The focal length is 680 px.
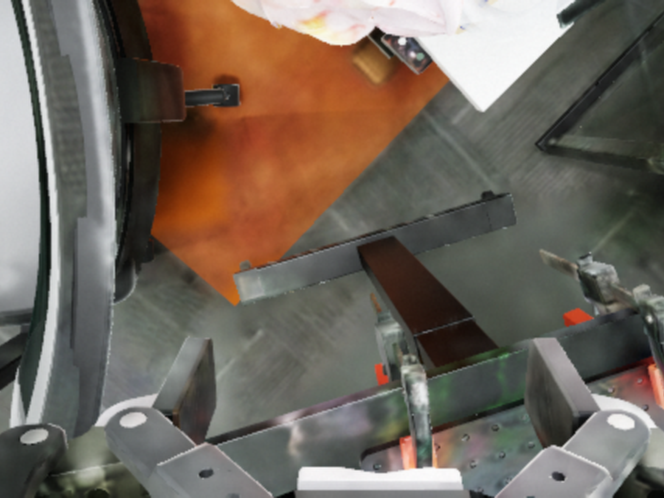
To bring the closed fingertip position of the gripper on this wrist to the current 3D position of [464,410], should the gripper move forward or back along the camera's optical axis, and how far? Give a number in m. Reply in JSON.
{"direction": "forward", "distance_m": 0.352}

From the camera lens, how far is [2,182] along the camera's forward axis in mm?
828

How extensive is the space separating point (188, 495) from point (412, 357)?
0.41 meters

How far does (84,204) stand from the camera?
34.6 cm

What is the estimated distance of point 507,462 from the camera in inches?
21.88

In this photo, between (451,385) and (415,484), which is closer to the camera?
(415,484)

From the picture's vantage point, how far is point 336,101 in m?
1.41

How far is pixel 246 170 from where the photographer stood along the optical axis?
1.43 metres

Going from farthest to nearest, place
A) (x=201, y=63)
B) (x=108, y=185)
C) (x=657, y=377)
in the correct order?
1. (x=201, y=63)
2. (x=657, y=377)
3. (x=108, y=185)

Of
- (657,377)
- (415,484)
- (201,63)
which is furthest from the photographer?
(201,63)

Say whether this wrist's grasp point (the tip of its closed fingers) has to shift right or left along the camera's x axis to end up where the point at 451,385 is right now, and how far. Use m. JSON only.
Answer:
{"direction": "right", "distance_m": 0.086}

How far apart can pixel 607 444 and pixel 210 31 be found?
1.35 m

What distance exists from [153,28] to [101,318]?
1.12 metres

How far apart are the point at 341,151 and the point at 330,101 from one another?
10.5 cm

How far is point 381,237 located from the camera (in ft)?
4.51

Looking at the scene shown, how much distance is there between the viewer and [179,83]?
89.6cm

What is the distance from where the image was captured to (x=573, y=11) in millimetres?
528

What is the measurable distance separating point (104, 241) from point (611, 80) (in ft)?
4.31

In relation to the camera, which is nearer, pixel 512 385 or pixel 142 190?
pixel 512 385

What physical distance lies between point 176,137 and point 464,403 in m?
1.01

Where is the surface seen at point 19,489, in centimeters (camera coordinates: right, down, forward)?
(-5.5, 4.3, 12.2)

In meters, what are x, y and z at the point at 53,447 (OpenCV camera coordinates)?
(-0.054, 0.039, 0.134)

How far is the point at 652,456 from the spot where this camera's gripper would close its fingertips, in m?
0.09

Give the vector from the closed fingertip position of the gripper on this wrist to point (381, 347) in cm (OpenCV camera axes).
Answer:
(3.3, 5.9, 40.0)

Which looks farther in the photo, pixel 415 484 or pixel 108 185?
pixel 108 185

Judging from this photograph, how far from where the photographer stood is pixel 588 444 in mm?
132

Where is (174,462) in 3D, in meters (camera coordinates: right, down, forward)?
(-0.028, 0.038, 0.122)
